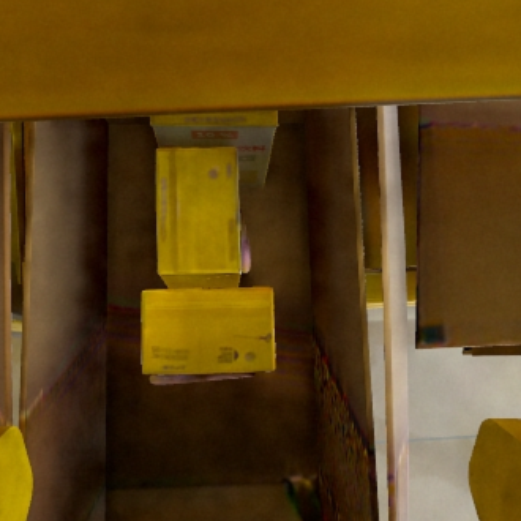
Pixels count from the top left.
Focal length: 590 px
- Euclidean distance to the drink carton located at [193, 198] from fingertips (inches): 8.3
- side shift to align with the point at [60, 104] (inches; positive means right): -1.1
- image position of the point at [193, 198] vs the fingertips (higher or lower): higher
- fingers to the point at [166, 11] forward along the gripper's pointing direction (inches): 0.3
